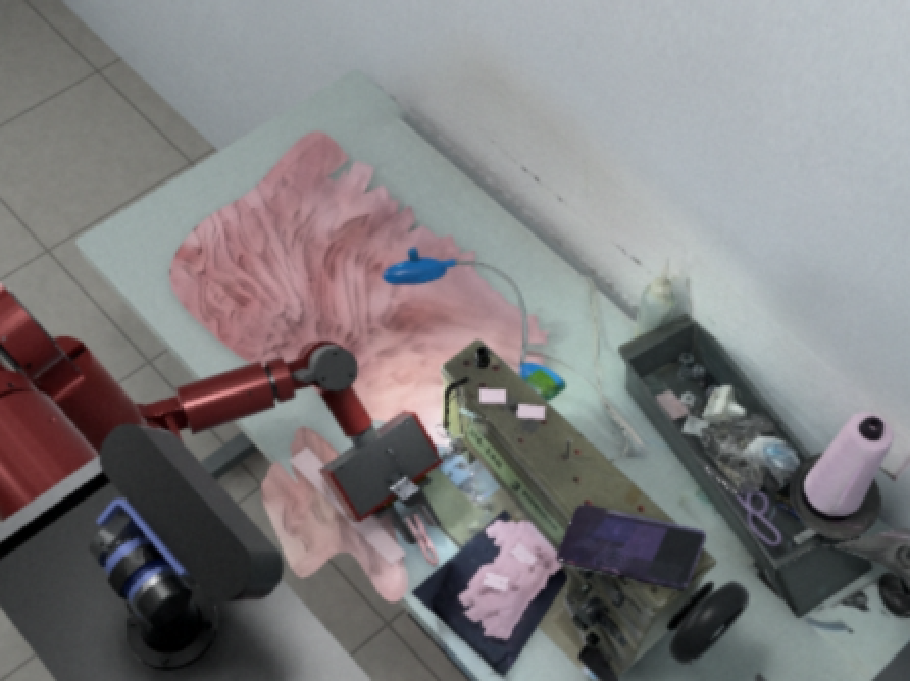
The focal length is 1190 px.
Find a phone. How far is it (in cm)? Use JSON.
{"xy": [678, 547], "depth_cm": 140.1}
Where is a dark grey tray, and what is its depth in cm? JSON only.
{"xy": [815, 582], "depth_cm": 165.8}
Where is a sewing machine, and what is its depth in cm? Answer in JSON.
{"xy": [547, 488], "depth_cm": 145.7}
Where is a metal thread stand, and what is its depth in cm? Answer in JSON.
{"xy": [902, 592], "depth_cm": 166.1}
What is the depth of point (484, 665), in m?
1.610
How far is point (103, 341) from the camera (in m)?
2.736
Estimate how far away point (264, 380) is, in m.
1.505
